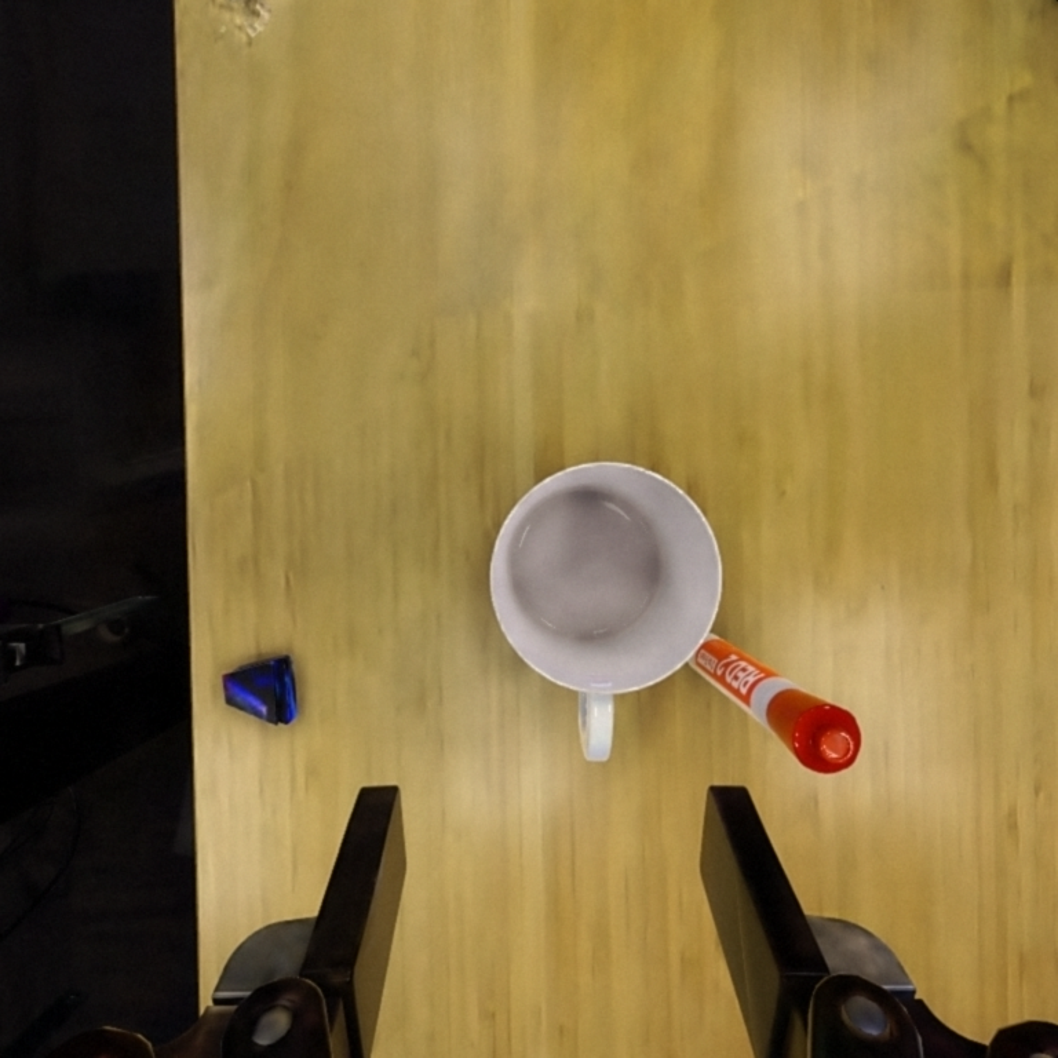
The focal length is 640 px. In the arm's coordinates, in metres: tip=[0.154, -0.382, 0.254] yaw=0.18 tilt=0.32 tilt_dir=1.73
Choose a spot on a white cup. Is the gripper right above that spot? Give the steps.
White cup: at (594, 619)
Where the gripper would land: (537, 652)
Offset right in the picture ≈ 0.023 m
Offset up in the picture ≈ 0.017 m
Picture right, in the arm's axes = (cos(yaw), sin(yaw)) = (cos(0.18), sin(0.18)) = (0.984, 0.179)
Picture up, in the arm's axes = (-sin(yaw), cos(yaw)) = (-0.179, 0.984)
Move = offset right × picture right + offset up × picture up = 0.023 × (0.984, 0.179) + 0.017 × (-0.179, 0.984) = (0.020, 0.021) m
Target = tip + move = (0.154, -0.382) + (0.020, 0.021) = (0.174, -0.361) m
Distance to move = √(0.020² + 0.021²) = 0.029 m
Lined up (within 0.02 m)? 0.029 ≥ 0.02, so no
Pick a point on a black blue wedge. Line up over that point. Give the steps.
Black blue wedge: at (274, 686)
Where the gripper would land: (537, 652)
Offset right in the picture ≈ -0.112 m
Offset up in the picture ≈ -0.012 m
Picture right, in the arm's axes = (cos(yaw), sin(yaw)) = (cos(0.18), sin(0.18)) = (0.984, 0.179)
Picture up, in the arm's axes = (-sin(yaw), cos(yaw)) = (-0.179, 0.984)
Move = offset right × picture right + offset up × picture up = -0.112 × (0.984, 0.179) + (-0.012) × (-0.179, 0.984) = (-0.108, -0.032) m
Target = tip + move = (0.154, -0.382) + (-0.108, -0.032) = (0.046, -0.414) m
Distance to move = √((-0.108)² + (-0.032)²) = 0.113 m
Lined up before moving (within 0.02 m)? 0.113 ≥ 0.02, so no
